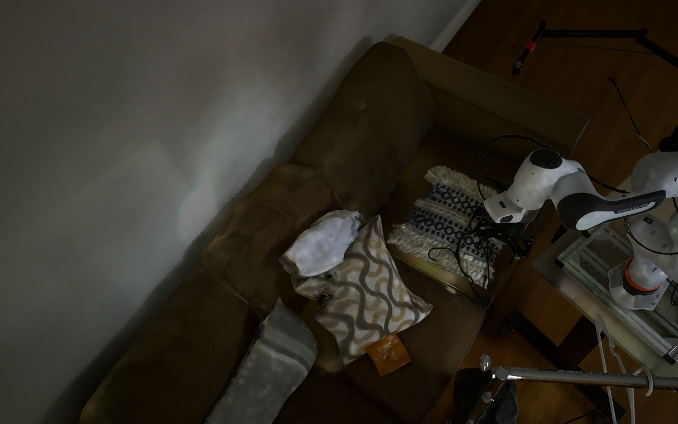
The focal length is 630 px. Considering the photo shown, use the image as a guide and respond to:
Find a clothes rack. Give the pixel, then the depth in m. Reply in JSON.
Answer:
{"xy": [560, 376], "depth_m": 1.224}

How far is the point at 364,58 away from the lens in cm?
266.9

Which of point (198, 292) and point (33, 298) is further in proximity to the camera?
point (198, 292)

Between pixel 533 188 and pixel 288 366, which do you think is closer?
pixel 533 188

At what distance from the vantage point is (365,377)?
2.419 metres

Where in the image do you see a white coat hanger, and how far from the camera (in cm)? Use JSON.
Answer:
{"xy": [601, 325], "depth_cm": 146.8}

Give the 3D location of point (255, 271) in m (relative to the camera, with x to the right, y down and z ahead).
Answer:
(-0.314, 0.222, 2.362)

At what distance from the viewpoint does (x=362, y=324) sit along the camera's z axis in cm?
235.3

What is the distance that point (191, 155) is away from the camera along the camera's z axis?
2083 millimetres

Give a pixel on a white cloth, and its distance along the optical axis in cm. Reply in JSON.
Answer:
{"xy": [324, 233], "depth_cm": 237.6}

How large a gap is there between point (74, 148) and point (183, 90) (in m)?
0.393

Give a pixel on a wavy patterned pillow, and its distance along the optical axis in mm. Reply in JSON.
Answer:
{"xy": [363, 316], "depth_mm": 2343}

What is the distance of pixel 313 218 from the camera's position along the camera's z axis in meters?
2.433

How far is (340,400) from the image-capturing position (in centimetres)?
239.8

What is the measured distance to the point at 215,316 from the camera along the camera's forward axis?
2227 mm

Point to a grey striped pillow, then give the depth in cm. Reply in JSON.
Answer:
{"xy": [276, 358], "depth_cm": 228.4}

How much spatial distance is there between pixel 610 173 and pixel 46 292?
2746 millimetres

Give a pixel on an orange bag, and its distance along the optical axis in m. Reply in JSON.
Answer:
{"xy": [395, 354], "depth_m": 2.420}

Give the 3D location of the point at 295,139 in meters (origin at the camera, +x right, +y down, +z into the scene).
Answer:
(-0.187, -0.310, 2.689)

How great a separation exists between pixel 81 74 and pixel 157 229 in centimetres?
71.1

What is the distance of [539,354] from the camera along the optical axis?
2863mm

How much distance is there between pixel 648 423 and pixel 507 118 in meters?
1.442

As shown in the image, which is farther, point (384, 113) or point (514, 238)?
point (384, 113)
